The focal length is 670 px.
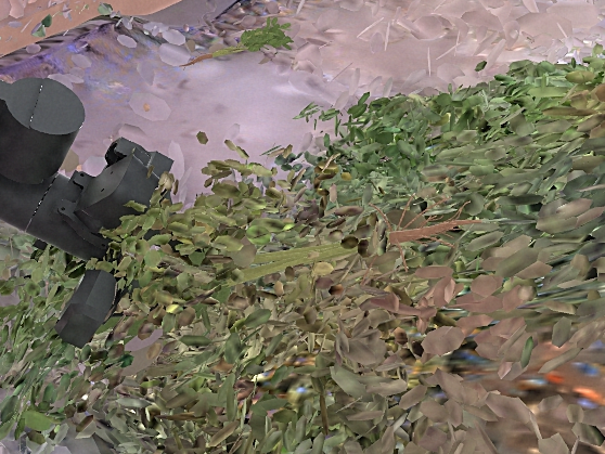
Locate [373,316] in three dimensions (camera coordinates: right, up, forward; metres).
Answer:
(0.062, -0.079, 0.591)

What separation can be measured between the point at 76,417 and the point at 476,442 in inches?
19.70

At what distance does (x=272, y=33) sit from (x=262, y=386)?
0.816 metres

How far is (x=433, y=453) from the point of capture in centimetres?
46.3

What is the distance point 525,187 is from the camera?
534mm

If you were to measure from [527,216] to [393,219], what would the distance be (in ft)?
0.456

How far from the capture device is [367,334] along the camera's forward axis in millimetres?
506

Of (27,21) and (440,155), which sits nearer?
(440,155)

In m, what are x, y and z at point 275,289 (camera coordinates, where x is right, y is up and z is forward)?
(-0.020, -0.048, 0.512)

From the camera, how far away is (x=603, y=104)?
2.239ft

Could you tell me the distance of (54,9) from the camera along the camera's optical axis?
107.8 centimetres

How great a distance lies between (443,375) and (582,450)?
10.6 cm

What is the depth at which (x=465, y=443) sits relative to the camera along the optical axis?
1.473 ft

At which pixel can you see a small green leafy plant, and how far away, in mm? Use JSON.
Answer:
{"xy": [268, 35], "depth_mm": 1283}

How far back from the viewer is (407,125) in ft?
3.158

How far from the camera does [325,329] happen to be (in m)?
0.582

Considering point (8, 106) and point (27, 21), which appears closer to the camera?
point (8, 106)

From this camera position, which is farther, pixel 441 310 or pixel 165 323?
pixel 441 310
